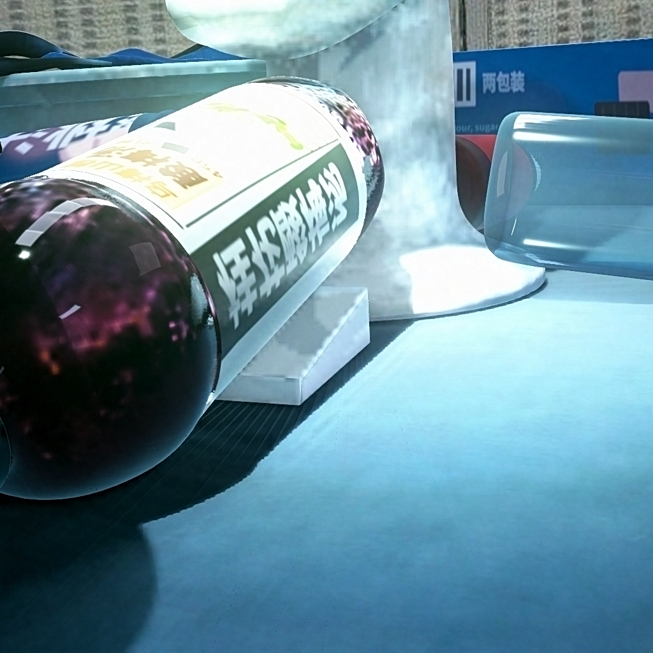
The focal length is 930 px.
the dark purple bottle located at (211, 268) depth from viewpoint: 19.1cm
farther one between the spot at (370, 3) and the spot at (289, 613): the spot at (370, 3)
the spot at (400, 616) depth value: 14.2cm
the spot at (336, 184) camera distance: 25.6cm
